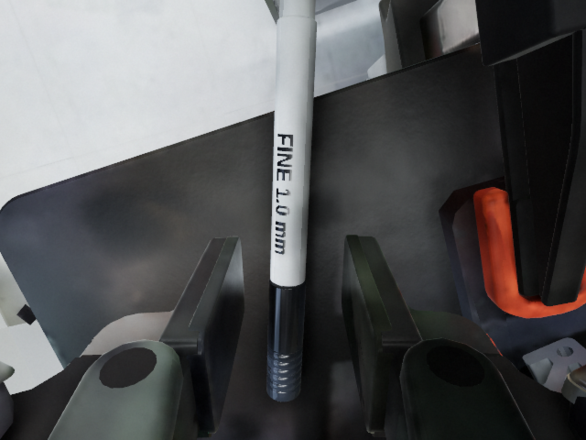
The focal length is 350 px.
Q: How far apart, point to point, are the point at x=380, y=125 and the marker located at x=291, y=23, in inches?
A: 1.5in.
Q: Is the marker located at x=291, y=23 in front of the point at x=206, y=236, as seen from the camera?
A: Yes.
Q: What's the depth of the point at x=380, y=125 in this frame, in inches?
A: 4.3in.
